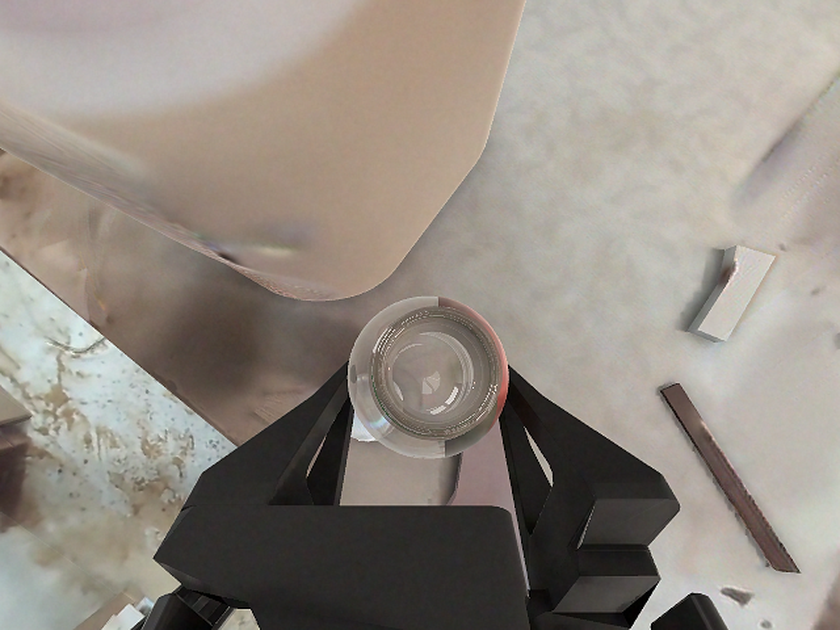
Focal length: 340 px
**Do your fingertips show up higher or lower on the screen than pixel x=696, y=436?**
higher

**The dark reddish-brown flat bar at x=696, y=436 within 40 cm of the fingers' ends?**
yes

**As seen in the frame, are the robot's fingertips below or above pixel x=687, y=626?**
above

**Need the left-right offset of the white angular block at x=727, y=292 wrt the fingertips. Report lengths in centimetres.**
27.1 cm right

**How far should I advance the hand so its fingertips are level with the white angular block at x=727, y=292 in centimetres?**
15.0 cm

